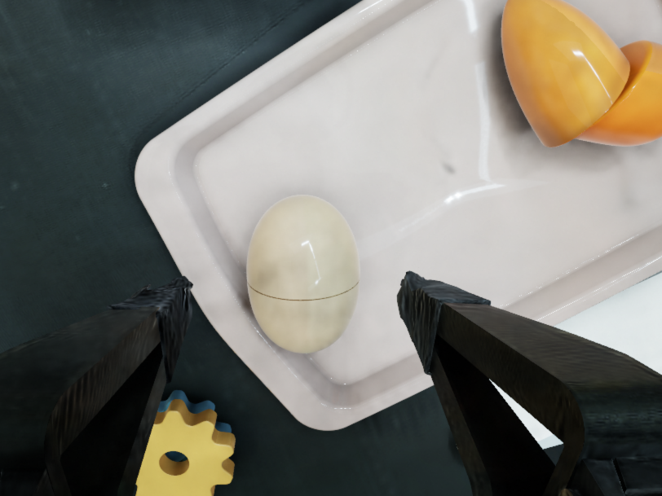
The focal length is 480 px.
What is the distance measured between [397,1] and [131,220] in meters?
0.131

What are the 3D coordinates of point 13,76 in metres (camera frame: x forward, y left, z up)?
(0.174, 0.120, 0.065)

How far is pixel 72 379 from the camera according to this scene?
0.076 meters

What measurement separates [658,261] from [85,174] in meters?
0.234

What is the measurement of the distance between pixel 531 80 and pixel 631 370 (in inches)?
4.50

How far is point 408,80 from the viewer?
0.611 feet

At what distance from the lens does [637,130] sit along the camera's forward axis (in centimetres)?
17.0

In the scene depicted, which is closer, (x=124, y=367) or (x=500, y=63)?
(x=124, y=367)

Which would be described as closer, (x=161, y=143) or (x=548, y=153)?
(x=161, y=143)

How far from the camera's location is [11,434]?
0.219 ft

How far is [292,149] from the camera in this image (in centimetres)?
19.0

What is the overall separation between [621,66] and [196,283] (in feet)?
0.546

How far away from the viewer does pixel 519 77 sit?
0.171 meters

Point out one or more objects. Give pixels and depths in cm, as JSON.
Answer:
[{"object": "egg", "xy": [289, 248], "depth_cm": 16.1}]

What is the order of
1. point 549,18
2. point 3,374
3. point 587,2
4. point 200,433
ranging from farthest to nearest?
point 200,433, point 587,2, point 549,18, point 3,374

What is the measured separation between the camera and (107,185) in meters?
0.190

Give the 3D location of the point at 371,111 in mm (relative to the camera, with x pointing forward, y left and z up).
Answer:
(188, -15, 53)

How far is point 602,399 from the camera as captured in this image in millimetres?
77
